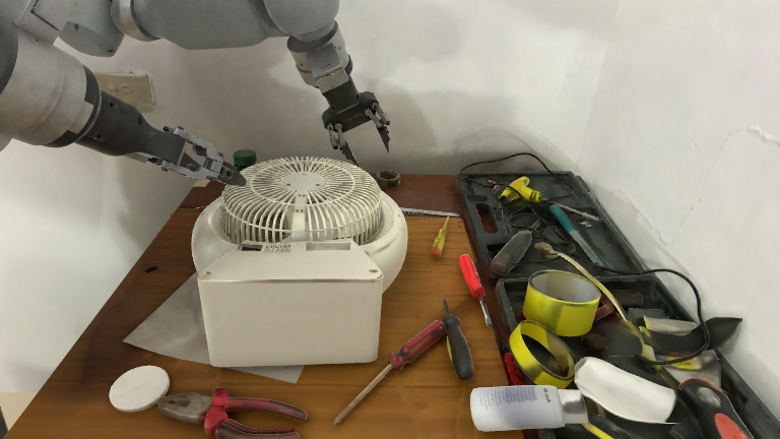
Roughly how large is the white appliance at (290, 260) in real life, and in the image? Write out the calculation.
Real size ≈ 25.6 cm
Opposite edges: (193, 264), (405, 257)
Size in pixels = √((405 − 193)² + (264 − 257)²) = 212 px
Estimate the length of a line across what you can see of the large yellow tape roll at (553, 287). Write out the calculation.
Real size ≈ 8.2 cm
Opposite edges: (526, 292), (594, 313)
Size in pixels = √((594 − 526)² + (313 − 292)²) = 71 px
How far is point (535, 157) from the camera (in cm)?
95.8
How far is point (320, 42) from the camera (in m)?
0.629
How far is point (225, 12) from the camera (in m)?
0.611
